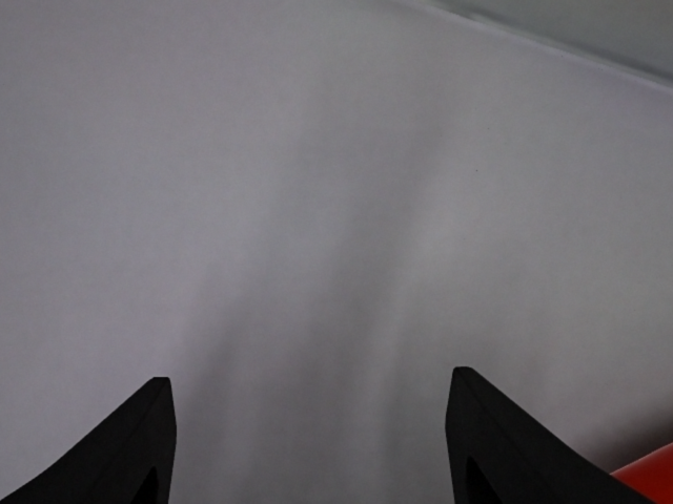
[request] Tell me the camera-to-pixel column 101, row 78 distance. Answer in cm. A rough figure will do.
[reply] Approximately 22 cm.
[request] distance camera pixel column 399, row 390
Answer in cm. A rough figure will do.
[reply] The depth is 20 cm.
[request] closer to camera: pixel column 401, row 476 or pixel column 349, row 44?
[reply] That's pixel column 401, row 476.
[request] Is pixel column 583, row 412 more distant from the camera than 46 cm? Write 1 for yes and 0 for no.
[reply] 0
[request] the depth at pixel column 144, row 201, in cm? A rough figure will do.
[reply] Approximately 21 cm.
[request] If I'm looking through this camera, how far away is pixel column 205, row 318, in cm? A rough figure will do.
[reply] About 20 cm.
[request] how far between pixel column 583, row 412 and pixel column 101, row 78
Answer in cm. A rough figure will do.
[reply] Just about 19 cm.
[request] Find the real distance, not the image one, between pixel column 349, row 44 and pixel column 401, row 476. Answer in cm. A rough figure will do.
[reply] My estimate is 14 cm.
